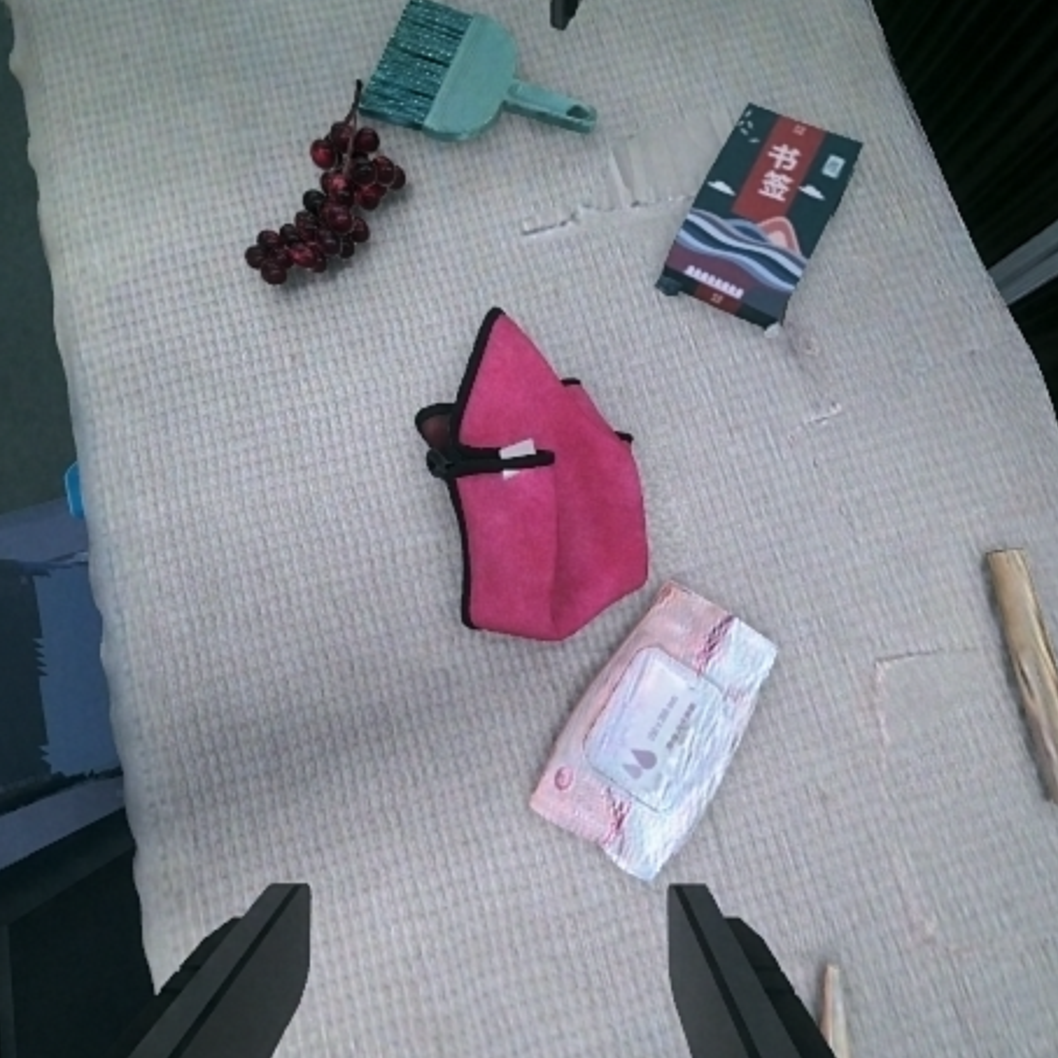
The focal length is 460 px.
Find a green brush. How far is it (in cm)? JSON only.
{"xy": [471, 66], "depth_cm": 37.6}
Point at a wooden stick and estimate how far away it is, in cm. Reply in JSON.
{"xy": [1031, 623], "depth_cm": 30.7}
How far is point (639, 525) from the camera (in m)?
0.29
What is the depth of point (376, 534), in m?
0.34
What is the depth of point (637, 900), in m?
0.30
